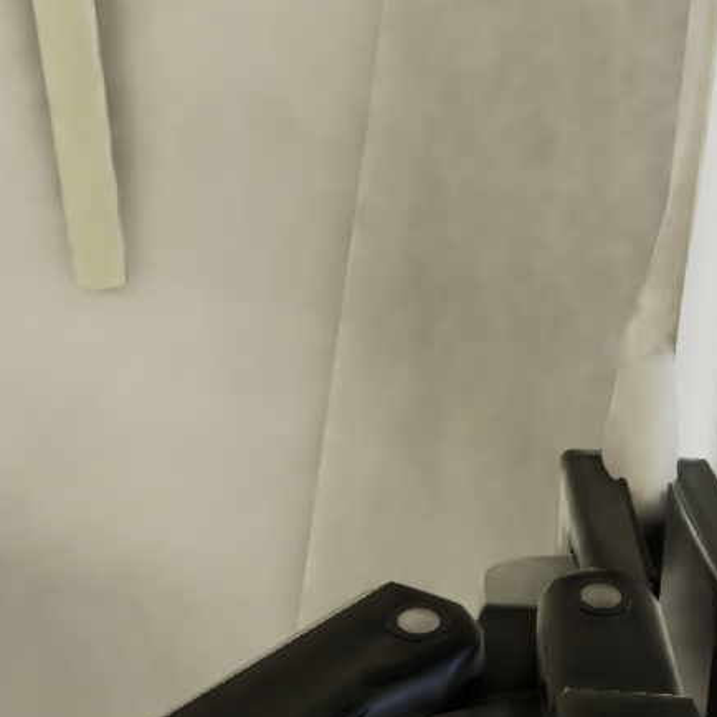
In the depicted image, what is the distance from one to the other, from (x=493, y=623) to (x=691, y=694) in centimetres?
2.9

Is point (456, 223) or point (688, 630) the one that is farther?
point (456, 223)

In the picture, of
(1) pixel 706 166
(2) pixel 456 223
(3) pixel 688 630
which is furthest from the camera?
(2) pixel 456 223

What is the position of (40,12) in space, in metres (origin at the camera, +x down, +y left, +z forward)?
(-0.066, 0.061, 0.233)

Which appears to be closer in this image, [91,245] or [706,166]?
[706,166]

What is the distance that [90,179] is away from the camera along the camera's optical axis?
0.247 m

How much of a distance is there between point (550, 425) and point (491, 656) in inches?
5.56

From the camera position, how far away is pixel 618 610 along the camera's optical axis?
119mm

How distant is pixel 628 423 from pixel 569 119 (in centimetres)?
10.3

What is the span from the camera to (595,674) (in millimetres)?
109

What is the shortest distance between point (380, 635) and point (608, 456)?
5.3 cm

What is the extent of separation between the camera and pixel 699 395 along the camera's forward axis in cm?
23.1

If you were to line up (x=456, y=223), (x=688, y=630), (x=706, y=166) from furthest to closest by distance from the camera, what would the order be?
(x=456, y=223)
(x=706, y=166)
(x=688, y=630)

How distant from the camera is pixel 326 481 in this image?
0.871 ft

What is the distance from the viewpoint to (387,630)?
11.6 cm

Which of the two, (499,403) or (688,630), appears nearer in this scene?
(688,630)

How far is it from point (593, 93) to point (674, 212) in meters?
0.084

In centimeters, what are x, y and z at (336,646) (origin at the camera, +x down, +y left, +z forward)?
(2.6, 0.2, 11.2)

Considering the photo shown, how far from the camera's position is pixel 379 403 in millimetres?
260

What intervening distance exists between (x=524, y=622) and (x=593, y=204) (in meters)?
0.133

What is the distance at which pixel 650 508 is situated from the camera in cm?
15.2

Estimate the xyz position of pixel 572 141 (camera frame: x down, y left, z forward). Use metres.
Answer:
(-0.043, -0.043, 0.241)

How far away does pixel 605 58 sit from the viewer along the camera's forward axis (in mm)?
235
